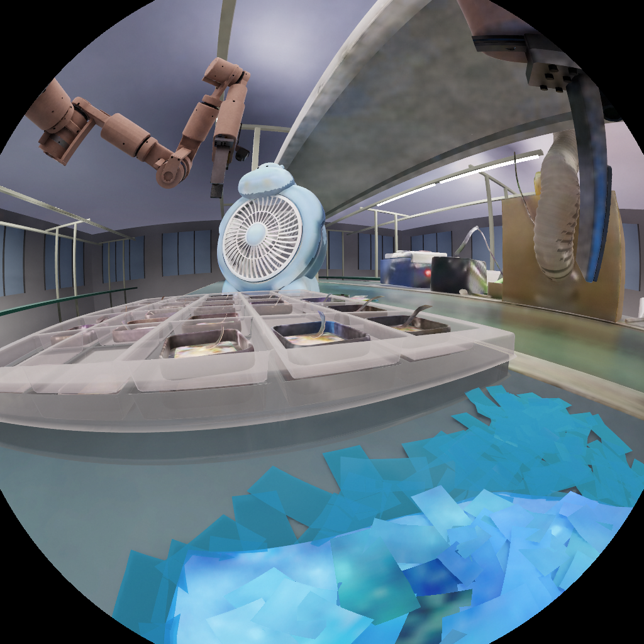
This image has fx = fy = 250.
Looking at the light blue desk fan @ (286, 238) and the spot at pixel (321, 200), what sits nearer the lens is the light blue desk fan @ (286, 238).
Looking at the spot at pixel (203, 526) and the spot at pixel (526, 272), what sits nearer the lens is the spot at pixel (203, 526).
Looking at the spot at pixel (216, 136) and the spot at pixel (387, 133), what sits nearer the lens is the spot at pixel (216, 136).
